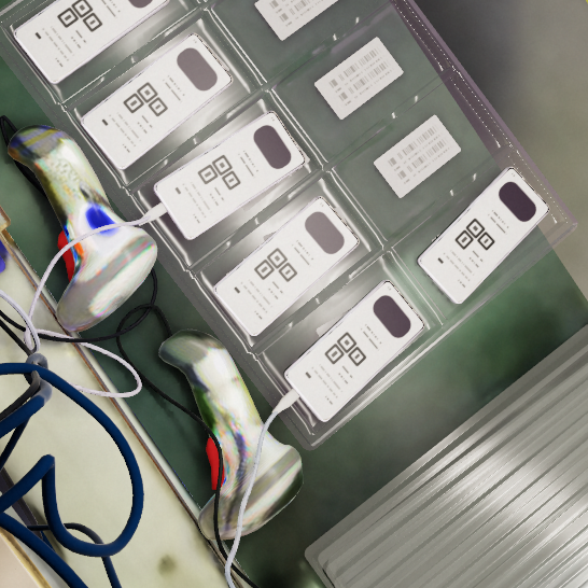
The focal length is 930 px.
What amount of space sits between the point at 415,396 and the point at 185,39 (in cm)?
41.2

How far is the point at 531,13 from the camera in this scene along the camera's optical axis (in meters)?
1.72

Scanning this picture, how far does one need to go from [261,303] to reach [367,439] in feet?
0.56

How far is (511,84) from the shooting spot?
1712 millimetres

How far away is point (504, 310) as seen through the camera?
3.084 ft

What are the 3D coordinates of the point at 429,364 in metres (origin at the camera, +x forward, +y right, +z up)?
(0.928, 0.133, -0.068)

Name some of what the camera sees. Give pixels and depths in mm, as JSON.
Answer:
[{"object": "scanner", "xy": [100, 259], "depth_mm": 803}]

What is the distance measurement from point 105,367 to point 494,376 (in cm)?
38.2

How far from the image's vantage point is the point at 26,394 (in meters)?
0.44

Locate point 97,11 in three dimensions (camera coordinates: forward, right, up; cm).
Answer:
(84.6, -18.4, 26.4)

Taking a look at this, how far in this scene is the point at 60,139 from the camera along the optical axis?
32.48 inches

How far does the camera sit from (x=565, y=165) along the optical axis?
173.6cm

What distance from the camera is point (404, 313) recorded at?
90.6 cm

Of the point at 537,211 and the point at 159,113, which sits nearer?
the point at 159,113

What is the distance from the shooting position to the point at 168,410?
885 millimetres

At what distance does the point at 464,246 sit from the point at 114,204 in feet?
1.12

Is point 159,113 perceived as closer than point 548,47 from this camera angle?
Yes

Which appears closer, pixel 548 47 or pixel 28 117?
pixel 28 117
